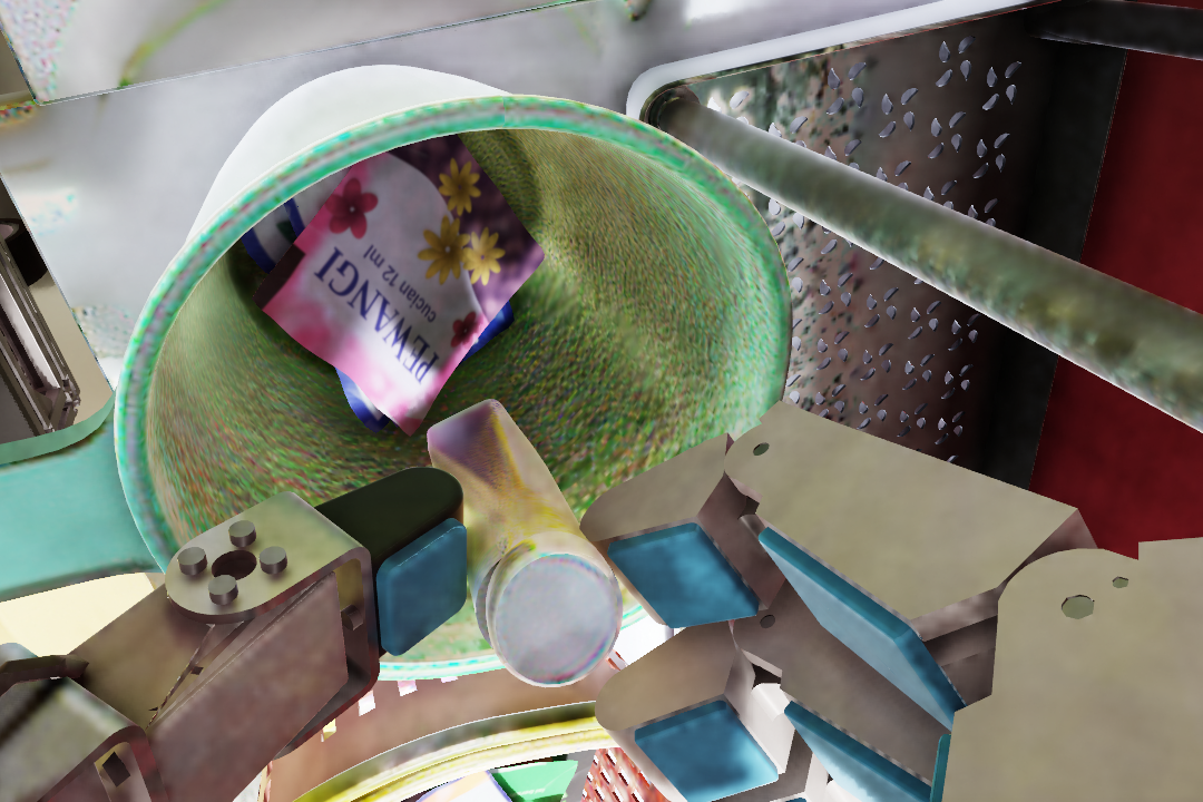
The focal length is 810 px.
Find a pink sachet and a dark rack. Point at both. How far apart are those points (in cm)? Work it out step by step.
Pink sachet: at (384, 304), depth ≈ 25.4 cm
Dark rack: at (1084, 75), depth ≈ 33.7 cm
Difference across the image ≈ 29.2 cm
Depth difference = 33.7 − 25.4 = 8.3 cm
Distance = √(difference across the image² + depth difference²) = √(29.2² + 8.3²) = 30.4 cm
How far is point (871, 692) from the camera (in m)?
0.124
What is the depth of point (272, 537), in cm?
12.5
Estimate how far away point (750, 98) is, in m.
0.306
